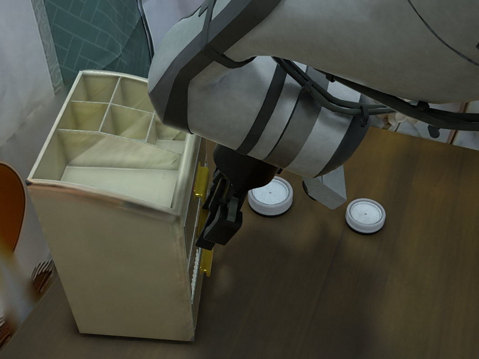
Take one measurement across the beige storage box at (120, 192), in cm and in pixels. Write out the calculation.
Physical size ≈ 33.3 cm
Endpoints: (110, 335), (129, 74)
Apparent size = √((129 − 110)² + (335 − 74)²) = 262 px
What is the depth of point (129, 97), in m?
0.725
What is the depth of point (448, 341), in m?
0.744
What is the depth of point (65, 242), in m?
0.625
